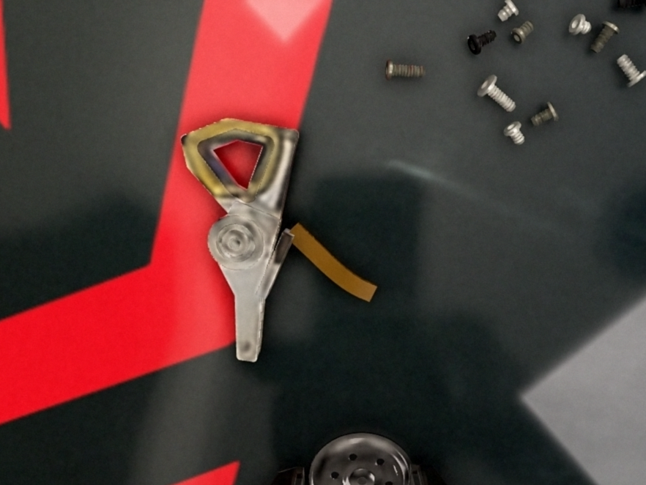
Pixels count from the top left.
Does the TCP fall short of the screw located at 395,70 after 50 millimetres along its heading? no
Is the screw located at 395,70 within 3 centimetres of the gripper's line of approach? no
